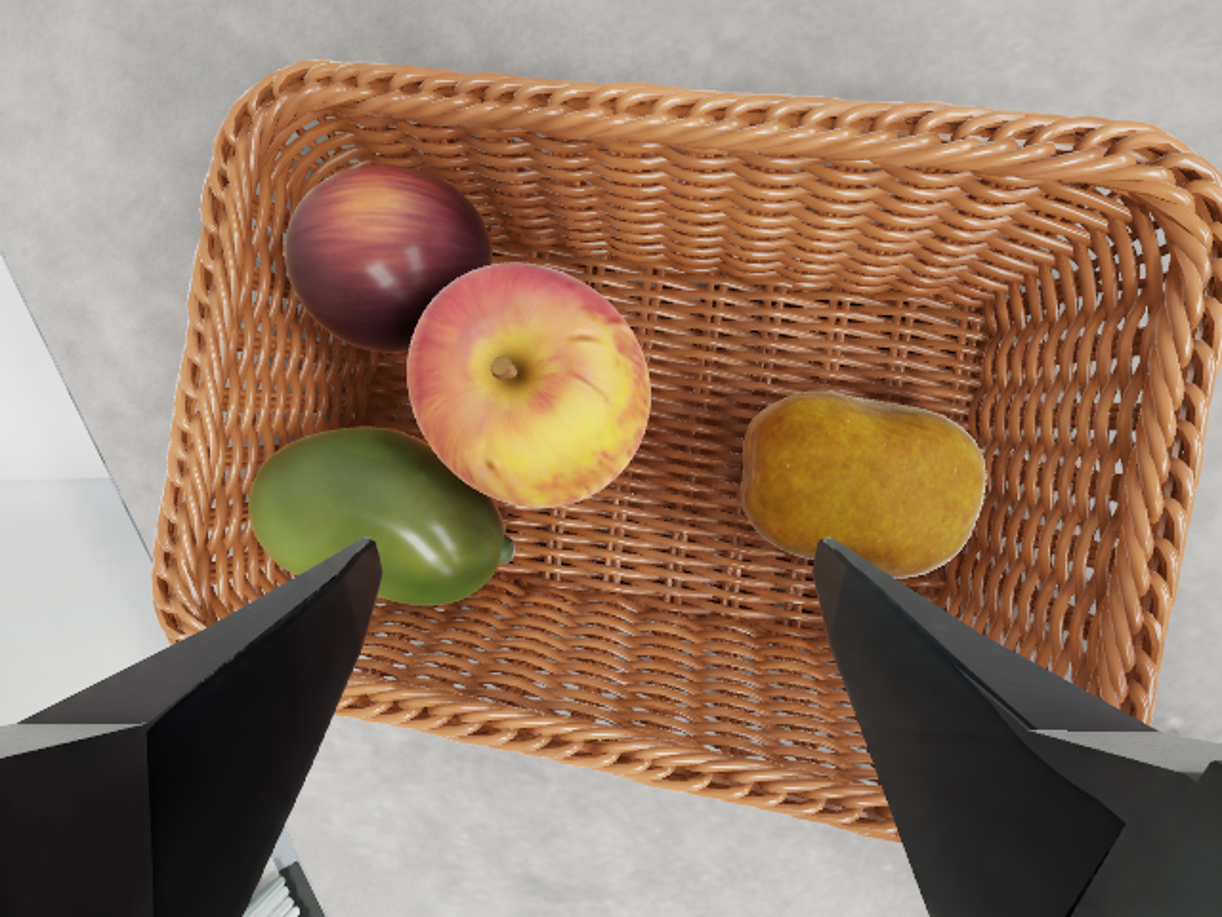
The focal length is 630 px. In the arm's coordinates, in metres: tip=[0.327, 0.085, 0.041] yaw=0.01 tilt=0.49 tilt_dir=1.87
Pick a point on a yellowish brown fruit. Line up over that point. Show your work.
Yellowish brown fruit: pixel (869, 476)
Spot straight below the gripper: (644, 517)
Gap right in the image ≈ 0.066 m
Gap up in the image ≈ 0.017 m
Image right, in the arm's axes = (cos(yaw), sin(yaw)) = (cos(0.01), sin(0.01)) = (1.000, 0.010)
Image up, in the arm's axes = (-sin(yaw), cos(yaw)) = (-0.010, 1.000)
Move = gap right × image right + gap up × image up = 0.066 × (1.000, 0.010) + 0.017 × (-0.010, 1.000) = (0.066, 0.018) m
Goal = tip + move = (0.327, 0.085) + (0.066, 0.018) = (0.393, 0.103) m
Distance to move = √(0.066² + 0.018²) = 0.068 m
Lined up already (within 0.02 m)? 0.068 ≥ 0.02, so no
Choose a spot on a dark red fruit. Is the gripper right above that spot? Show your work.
Dark red fruit: pixel (390, 262)
Spot straight below the gripper: (644, 517)
Gap right in the image ≈ -0.072 m
Gap up in the image ≈ 0.080 m
Image right, in the arm's axes = (cos(yaw), sin(yaw)) = (cos(0.01), sin(0.01)) = (1.000, 0.010)
Image up, in the arm's axes = (-sin(yaw), cos(yaw)) = (-0.010, 1.000)
Move = gap right × image right + gap up × image up = -0.072 × (1.000, 0.010) + 0.080 × (-0.010, 1.000) = (-0.073, 0.079) m
Goal = tip + move = (0.327, 0.085) + (-0.073, 0.079) = (0.254, 0.164) m
Distance to move = √((-0.073)² + 0.079²) = 0.108 m
Lined up (within 0.02 m)? 0.108 ≥ 0.02, so no
